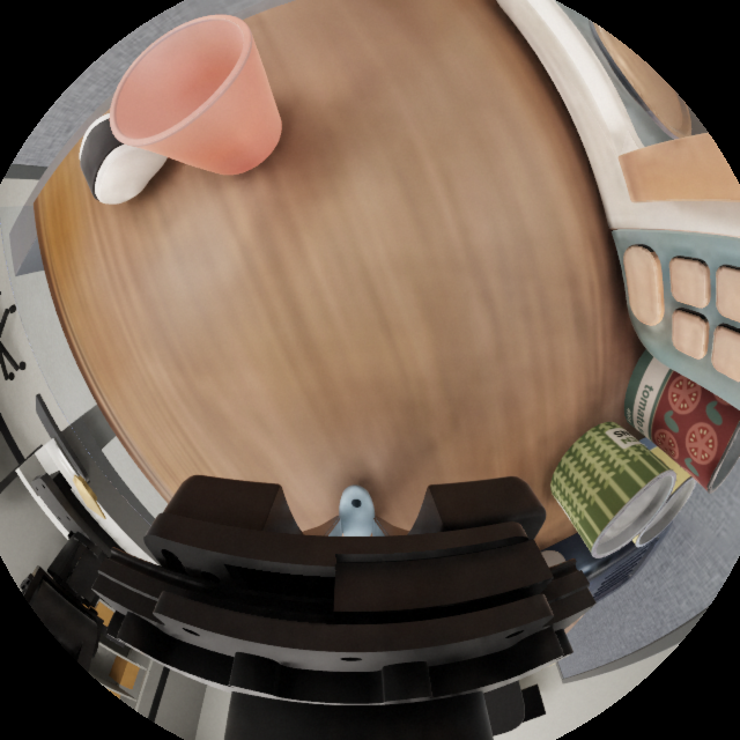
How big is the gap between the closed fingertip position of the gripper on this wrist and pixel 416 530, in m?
0.105

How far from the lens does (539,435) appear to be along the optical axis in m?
0.127

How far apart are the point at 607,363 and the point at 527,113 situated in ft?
0.414

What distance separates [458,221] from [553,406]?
0.098 meters

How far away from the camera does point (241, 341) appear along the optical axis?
106 mm

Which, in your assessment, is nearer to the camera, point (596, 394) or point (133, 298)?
point (133, 298)

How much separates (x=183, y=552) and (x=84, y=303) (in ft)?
0.508

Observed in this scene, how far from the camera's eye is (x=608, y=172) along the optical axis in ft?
0.224

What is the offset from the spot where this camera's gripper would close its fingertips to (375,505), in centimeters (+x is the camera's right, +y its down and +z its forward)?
(1.0, -1.1, -0.2)

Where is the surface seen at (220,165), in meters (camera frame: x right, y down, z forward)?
(-0.047, -0.065, 0.065)

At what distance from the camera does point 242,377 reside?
0.112m

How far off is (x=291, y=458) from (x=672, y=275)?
18.2cm

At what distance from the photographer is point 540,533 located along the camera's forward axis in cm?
16.2

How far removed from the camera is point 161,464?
13.1 cm

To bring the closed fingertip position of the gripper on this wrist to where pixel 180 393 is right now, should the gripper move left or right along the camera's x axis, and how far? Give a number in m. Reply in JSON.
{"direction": "left", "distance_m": 0.082}

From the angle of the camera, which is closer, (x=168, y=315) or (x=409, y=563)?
(x=409, y=563)

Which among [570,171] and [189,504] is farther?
[570,171]

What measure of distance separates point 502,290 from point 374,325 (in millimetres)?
53

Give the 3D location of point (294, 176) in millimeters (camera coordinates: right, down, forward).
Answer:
(-27, -70, 84)

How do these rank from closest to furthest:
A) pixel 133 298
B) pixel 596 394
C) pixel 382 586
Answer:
pixel 382 586 < pixel 133 298 < pixel 596 394

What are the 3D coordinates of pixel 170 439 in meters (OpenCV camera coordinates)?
(-0.107, 0.038, 0.124)

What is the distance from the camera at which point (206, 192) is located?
84 millimetres

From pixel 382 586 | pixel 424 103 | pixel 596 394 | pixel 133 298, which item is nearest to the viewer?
pixel 382 586

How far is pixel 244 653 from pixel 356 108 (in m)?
0.144

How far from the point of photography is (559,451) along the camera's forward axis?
0.132m

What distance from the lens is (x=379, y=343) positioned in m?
0.108
